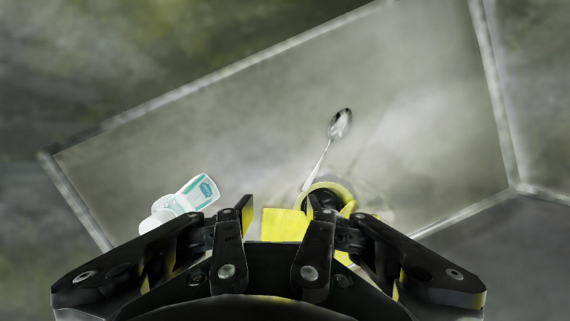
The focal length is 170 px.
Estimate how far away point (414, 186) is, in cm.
30.6
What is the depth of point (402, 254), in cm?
7.0
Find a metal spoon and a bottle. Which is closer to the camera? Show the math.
Metal spoon: pixel (341, 126), depth: about 27.1 cm
Bottle: pixel (181, 200), depth: about 18.7 cm
Comparison: 18.7 < 27.1
Closer to the camera: bottle
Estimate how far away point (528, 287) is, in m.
0.199
